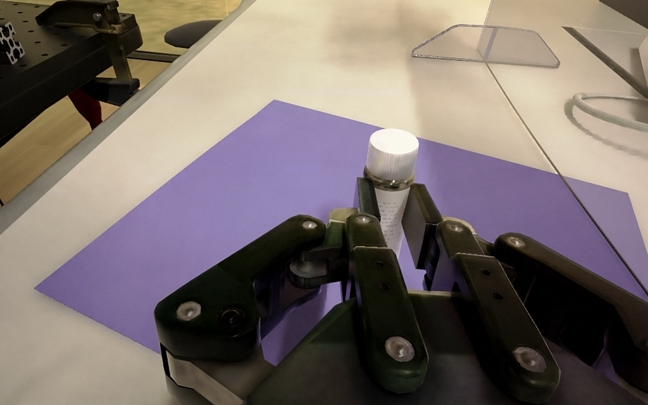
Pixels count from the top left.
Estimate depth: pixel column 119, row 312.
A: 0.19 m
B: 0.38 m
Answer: A
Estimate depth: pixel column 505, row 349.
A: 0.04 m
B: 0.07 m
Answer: B
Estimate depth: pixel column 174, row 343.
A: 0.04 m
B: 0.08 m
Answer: B
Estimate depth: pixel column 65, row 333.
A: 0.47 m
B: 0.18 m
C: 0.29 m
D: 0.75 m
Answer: B
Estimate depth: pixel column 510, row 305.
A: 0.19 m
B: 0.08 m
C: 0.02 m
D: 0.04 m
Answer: B
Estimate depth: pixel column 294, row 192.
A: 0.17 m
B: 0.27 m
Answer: B
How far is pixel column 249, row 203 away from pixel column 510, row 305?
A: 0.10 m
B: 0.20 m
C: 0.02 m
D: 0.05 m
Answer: B
